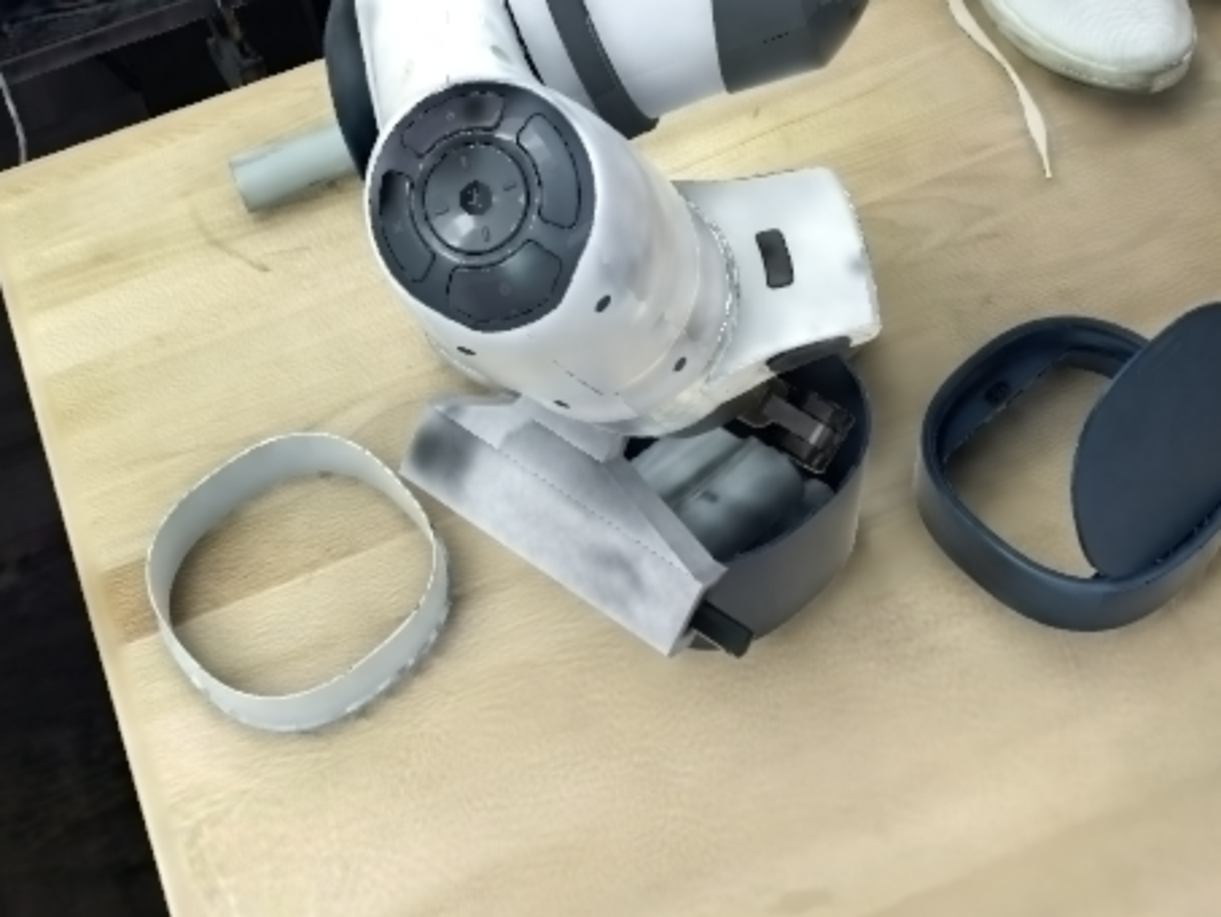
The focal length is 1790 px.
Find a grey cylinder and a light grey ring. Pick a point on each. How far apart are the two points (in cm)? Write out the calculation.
Grey cylinder: at (289, 170), depth: about 97.4 cm
Light grey ring: at (213, 498), depth: about 87.2 cm
Offset in the image plane: about 17.4 cm
Depth offset = 97.4 - 87.2 = 10.2 cm
Distance = sqrt(offset in the image plane^2 + depth offset^2) = sqrt(17.4^2 + 10.2^2) = 20.2 cm
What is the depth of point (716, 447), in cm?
81.8
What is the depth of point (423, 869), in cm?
78.1
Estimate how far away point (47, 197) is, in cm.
101.4
